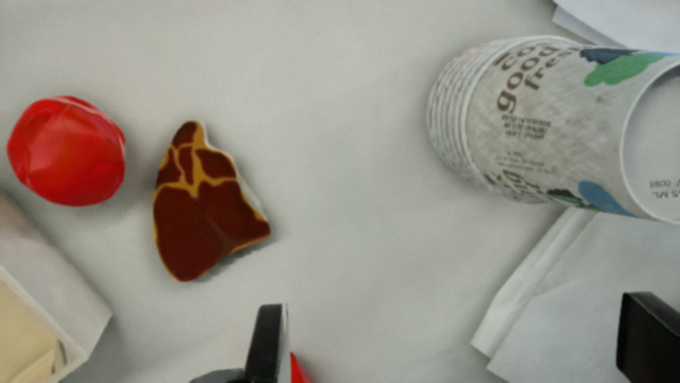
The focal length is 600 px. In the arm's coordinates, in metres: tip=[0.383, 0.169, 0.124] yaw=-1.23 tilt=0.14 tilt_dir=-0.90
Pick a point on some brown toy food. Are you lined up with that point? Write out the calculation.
Brown toy food: pixel (206, 182)
Going straight down, the gripper lands at: (328, 183)
Offset right in the picture ≈ -0.073 m
Offset up in the picture ≈ 0.007 m
Picture right, in the arm's axes = (cos(yaw), sin(yaw)) = (cos(-1.23), sin(-1.23)) = (0.334, -0.942)
Picture up, in the arm's axes = (-sin(yaw), cos(yaw)) = (0.942, 0.334)
Move = offset right × picture right + offset up × picture up = -0.073 × (0.334, -0.942) + 0.007 × (0.942, 0.334) = (-0.018, 0.071) m
Target = tip + move = (0.383, 0.169) + (-0.018, 0.071) = (0.365, 0.240) m
Distance to move = √((-0.018)² + 0.071²) = 0.073 m
Lined up (within 0.02 m)? 0.073 ≥ 0.02, so no
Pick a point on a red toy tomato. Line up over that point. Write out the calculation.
Red toy tomato: pixel (62, 170)
Going straight down, the gripper lands at: (328, 183)
Offset right in the picture ≈ -0.139 m
Offset up in the picture ≈ 0.023 m
Picture right, in the arm's axes = (cos(yaw), sin(yaw)) = (cos(-1.23), sin(-1.23)) = (0.334, -0.942)
Picture up, in the arm's axes = (-sin(yaw), cos(yaw)) = (0.942, 0.334)
Move = offset right × picture right + offset up × picture up = -0.139 × (0.334, -0.942) + 0.023 × (0.942, 0.334) = (-0.025, 0.139) m
Target = tip + move = (0.383, 0.169) + (-0.025, 0.139) = (0.358, 0.308) m
Distance to move = √((-0.025)² + 0.139²) = 0.141 m
Already lined up (within 0.02 m)? 0.141 ≥ 0.02, so no
